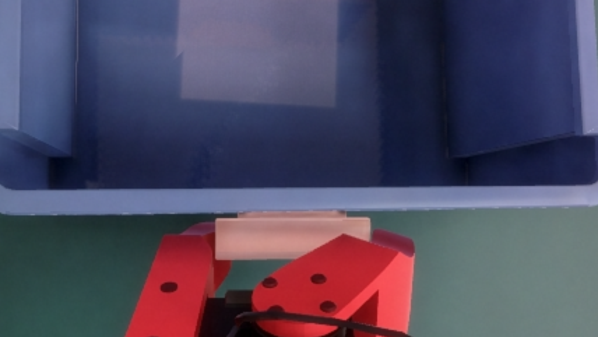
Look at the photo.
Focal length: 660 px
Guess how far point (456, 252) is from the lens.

About 21 cm.

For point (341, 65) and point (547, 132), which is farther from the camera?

Point (341, 65).

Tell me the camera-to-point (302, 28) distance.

About 19 cm.

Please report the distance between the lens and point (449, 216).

About 21 cm.

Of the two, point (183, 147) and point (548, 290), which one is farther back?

Point (548, 290).

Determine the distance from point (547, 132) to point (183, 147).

About 9 cm.

